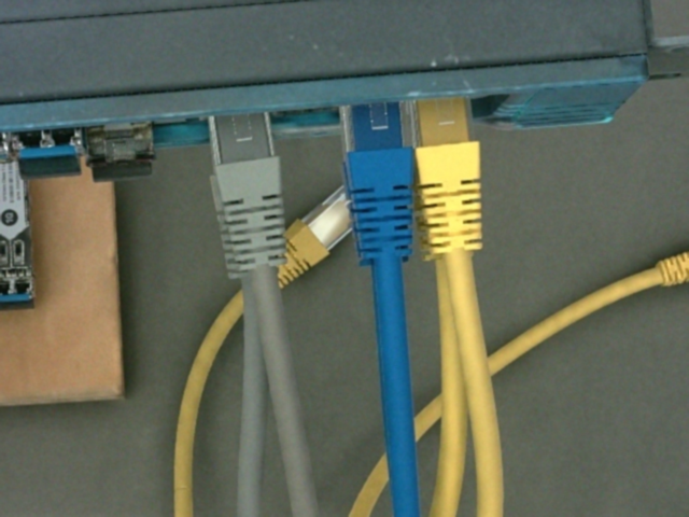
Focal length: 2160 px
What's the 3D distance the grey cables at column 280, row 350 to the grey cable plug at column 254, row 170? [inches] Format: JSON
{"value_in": 1.5}
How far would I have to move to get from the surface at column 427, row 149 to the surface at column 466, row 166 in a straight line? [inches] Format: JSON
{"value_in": 0.3}
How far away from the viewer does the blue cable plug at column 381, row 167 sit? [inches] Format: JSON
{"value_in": 17.3}
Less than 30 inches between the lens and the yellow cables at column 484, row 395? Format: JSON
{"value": true}
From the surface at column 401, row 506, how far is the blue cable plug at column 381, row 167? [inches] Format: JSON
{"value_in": 2.8}
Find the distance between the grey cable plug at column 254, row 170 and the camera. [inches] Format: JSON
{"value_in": 17.2}
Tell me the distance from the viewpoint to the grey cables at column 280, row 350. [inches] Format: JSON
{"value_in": 17.4}
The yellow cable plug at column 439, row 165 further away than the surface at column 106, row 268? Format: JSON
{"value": false}
